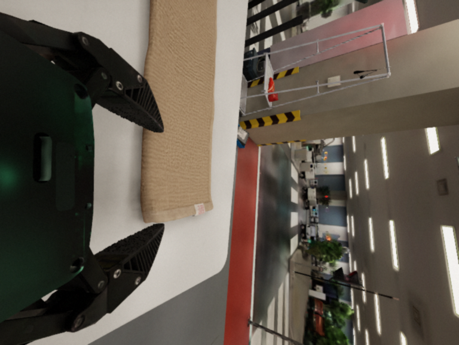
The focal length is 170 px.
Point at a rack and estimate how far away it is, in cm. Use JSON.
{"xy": [265, 92], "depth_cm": 189.9}
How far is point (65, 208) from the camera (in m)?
0.061
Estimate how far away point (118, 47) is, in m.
0.207
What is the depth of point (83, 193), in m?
0.067
